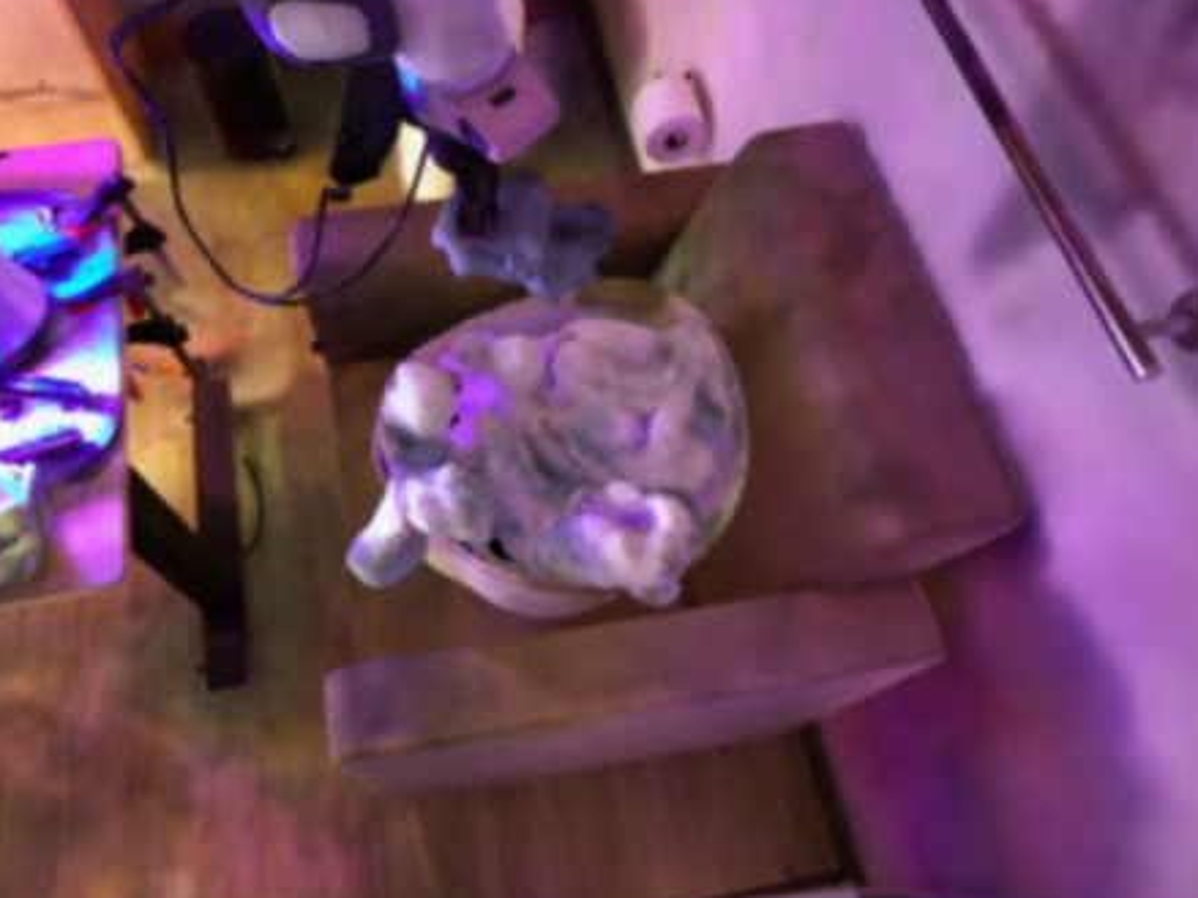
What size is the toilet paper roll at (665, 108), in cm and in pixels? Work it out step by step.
Actual span: about 15.5 cm
Edge pixels: (656, 79), (683, 160)
Span in pixels = sqrt((683 - 656)^2 + (160 - 79)^2) = 85 px
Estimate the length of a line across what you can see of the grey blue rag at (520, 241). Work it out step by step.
Actual span: about 9.8 cm
Edge pixels: (509, 280), (541, 177)
Span in pixels = sqrt((541 - 509)^2 + (280 - 177)^2) = 108 px
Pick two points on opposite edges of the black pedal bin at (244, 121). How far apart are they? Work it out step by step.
Actual span: about 19.9 cm
Edge pixels: (202, 103), (278, 72)
Span in pixels = sqrt((278 - 202)^2 + (103 - 72)^2) = 82 px
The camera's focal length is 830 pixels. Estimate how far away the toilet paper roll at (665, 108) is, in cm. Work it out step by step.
Distance from the camera = focal length * actual span / span in pixels = 830 * 15.5 / 85 = 151.4 cm
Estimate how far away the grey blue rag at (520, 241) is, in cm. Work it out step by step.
Distance from the camera = focal length * actual span / span in pixels = 830 * 9.8 / 108 = 75.3 cm
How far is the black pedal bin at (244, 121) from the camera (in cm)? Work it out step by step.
Distance from the camera = focal length * actual span / span in pixels = 830 * 19.9 / 82 = 201.4 cm
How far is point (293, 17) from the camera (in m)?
0.557
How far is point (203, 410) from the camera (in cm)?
174.4
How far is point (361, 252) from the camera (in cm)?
115.8
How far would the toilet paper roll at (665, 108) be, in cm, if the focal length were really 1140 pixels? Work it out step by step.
Distance from the camera = focal length * actual span / span in pixels = 1140 * 15.5 / 85 = 207.9 cm
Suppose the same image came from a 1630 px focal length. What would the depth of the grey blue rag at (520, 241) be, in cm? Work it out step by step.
Distance from the camera = focal length * actual span / span in pixels = 1630 * 9.8 / 108 = 147.9 cm
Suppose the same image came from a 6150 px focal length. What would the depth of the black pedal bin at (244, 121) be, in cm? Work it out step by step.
Distance from the camera = focal length * actual span / span in pixels = 6150 * 19.9 / 82 = 1492.5 cm
